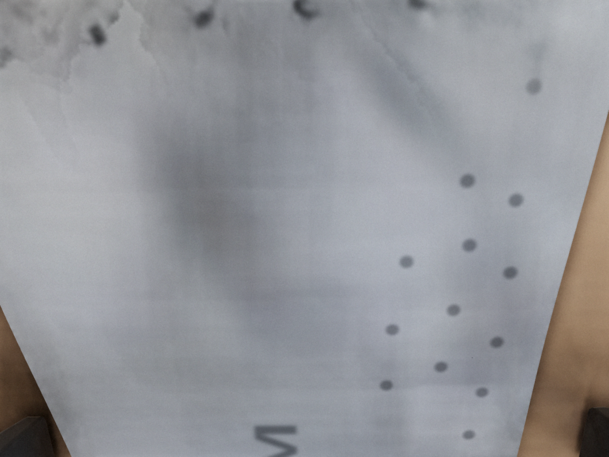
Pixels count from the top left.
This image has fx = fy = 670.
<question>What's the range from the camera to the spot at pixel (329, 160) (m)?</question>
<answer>Around 0.083 m</answer>
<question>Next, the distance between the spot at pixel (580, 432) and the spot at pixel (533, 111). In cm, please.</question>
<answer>Around 6.3 cm</answer>
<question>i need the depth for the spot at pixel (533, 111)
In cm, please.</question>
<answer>Around 8.0 cm</answer>
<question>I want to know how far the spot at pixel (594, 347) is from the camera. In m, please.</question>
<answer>Around 0.107 m</answer>
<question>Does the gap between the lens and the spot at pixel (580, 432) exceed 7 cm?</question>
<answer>Yep</answer>
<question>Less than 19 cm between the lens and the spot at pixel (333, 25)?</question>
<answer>Yep</answer>
